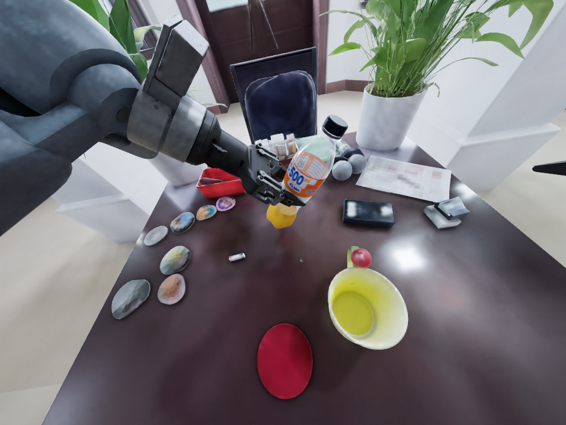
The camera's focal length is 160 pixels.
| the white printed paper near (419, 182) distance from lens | 44.1 cm |
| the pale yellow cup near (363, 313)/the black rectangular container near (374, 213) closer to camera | the pale yellow cup |
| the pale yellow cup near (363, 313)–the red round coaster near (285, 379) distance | 15.8 cm |
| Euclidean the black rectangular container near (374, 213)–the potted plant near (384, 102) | 31.4 cm |
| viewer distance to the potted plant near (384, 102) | 44.3 cm |
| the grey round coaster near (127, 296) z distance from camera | 36.2 cm |
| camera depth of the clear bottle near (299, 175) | 25.1 cm |
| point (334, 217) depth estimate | 41.6 cm |
